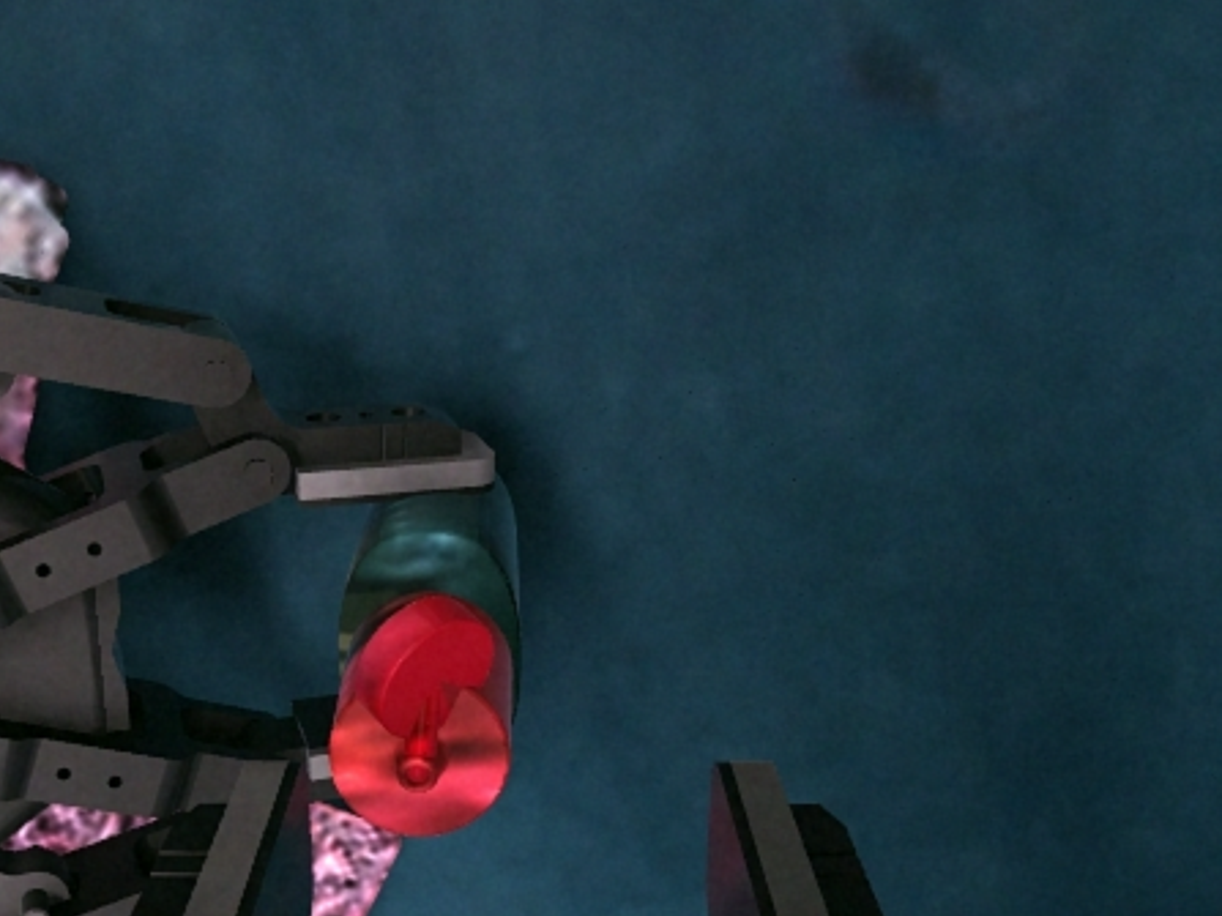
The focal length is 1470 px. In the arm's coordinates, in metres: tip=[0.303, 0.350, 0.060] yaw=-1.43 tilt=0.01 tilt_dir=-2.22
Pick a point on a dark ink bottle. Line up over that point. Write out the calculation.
Dark ink bottle: pixel (384, 561)
Going straight down, the gripper lands at: (509, 453)
Offset right in the picture: about -0.022 m
Offset up in the picture: about 0.004 m
Picture right, in the arm's axes = (cos(yaw), sin(yaw)) = (cos(-1.43), sin(-1.43)) = (0.140, -0.990)
Picture up, in the arm's axes = (-sin(yaw), cos(yaw)) = (0.990, 0.140)
Move = offset right * picture right + offset up * picture up = -0.022 * (0.140, -0.990) + 0.004 * (0.990, 0.140) = (0.001, 0.022) m
Target = tip + move = (0.303, 0.350) + (0.001, 0.022) = (0.304, 0.372) m
Length of the move = sqrt(0.001^2 + 0.022^2) = 0.022 m
Lined up already (within 0.02 m)? 0.022 >= 0.02, so no
